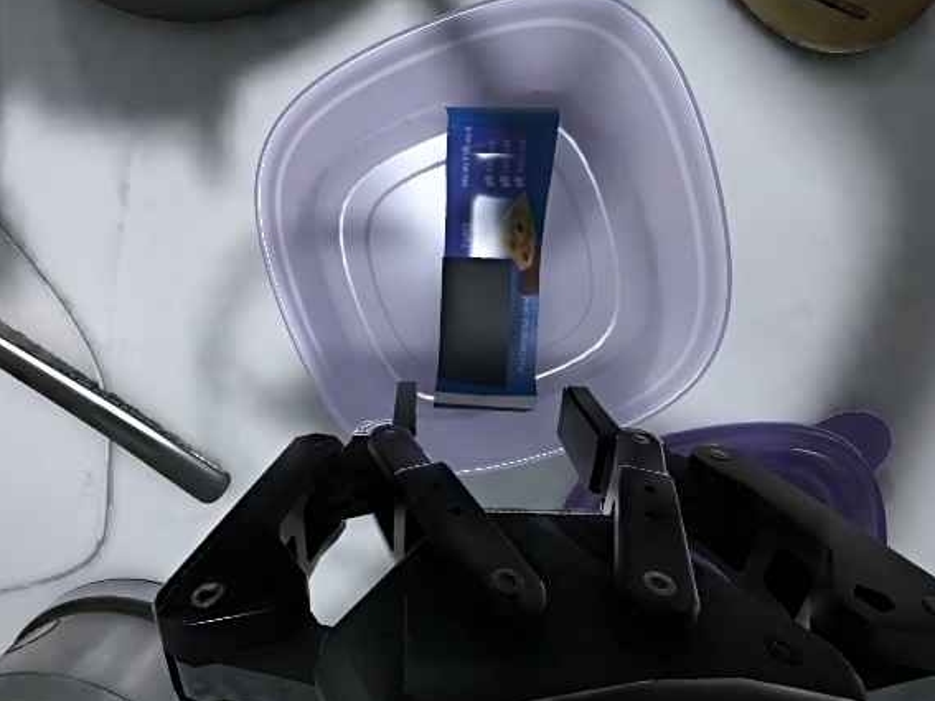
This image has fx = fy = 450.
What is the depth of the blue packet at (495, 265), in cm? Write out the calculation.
Real span ≈ 13.4 cm
Opposite edges: (490, 410), (502, 107)
Span in the image = √((502 − 490)² + (410 − 107)²) = 303 px
Distance from the camera = focal length × real span ÷ span in the image = 450 × 13.4 ÷ 303 = 19.9 cm
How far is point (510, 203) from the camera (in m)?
0.199
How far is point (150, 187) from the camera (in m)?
0.223
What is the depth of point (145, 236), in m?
0.228
